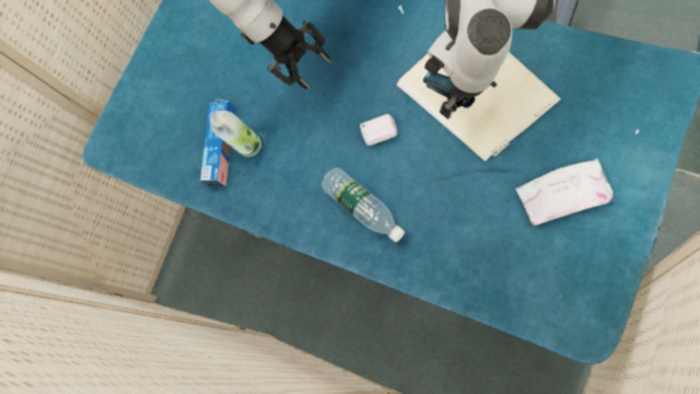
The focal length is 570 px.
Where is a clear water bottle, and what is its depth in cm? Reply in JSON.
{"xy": [366, 210], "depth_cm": 124.2}
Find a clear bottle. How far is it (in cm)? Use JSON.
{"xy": [232, 125], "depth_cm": 128.8}
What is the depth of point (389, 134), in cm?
132.6
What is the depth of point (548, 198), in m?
1.186
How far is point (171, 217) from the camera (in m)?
2.181
